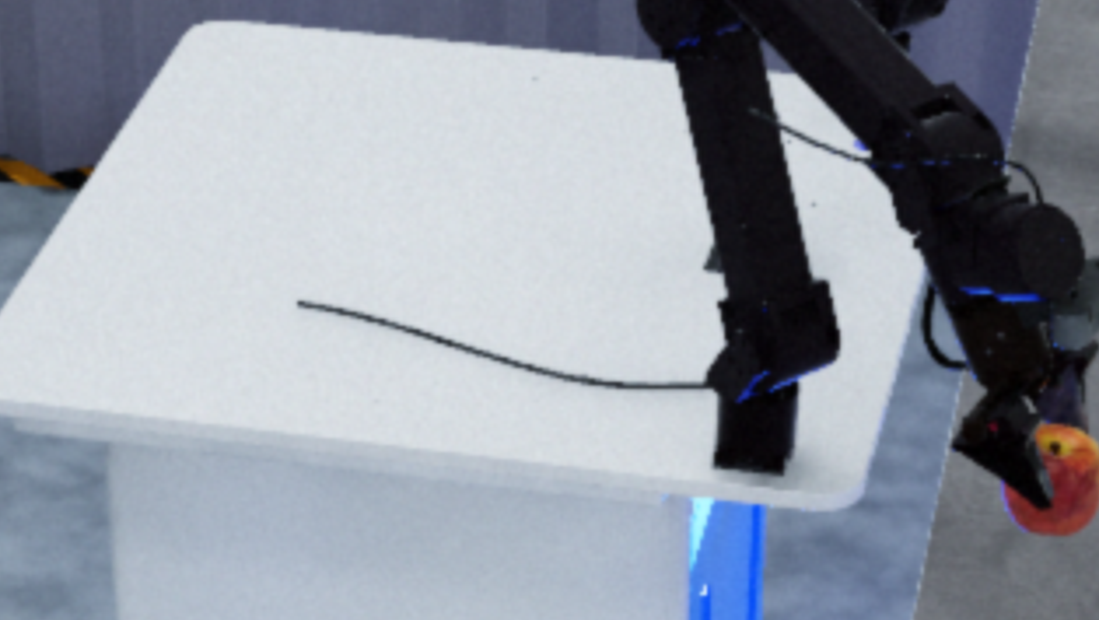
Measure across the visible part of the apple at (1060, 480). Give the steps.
Real span ≈ 7.9 cm
Edge pixels: (1025, 531), (1090, 438)
Span in pixels = √((1090 - 1025)² + (531 - 438)²) = 113 px
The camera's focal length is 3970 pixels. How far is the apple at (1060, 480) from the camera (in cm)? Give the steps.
Distance from the camera = focal length · real span / span in pixels = 3970 · 7.9 / 113 = 277.5 cm
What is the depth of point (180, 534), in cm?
331.0
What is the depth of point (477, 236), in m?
3.319
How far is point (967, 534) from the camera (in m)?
2.924
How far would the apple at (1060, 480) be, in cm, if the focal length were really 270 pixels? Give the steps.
Distance from the camera = focal length · real span / span in pixels = 270 · 7.9 / 113 = 18.9 cm
